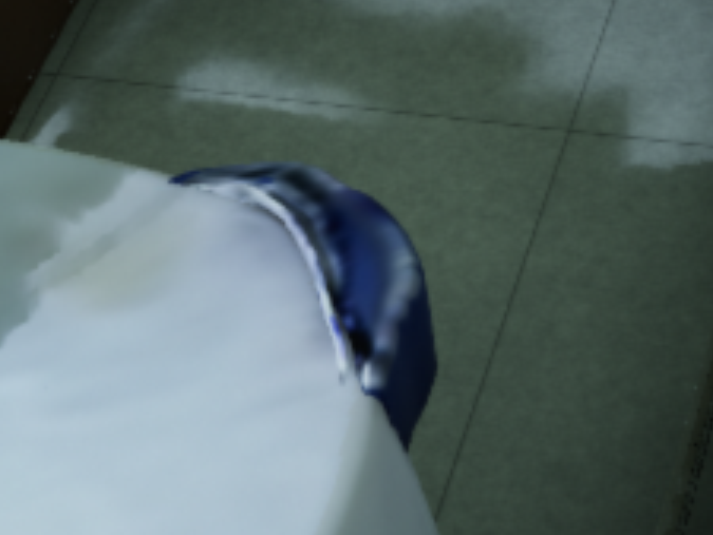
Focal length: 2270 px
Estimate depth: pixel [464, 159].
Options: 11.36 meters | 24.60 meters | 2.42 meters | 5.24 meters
2.42 meters
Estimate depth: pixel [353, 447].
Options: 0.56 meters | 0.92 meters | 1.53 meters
1.53 meters
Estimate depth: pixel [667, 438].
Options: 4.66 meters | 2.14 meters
2.14 meters
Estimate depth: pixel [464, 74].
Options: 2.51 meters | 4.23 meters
2.51 meters
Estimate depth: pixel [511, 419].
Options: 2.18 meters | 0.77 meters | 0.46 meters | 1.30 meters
2.18 meters
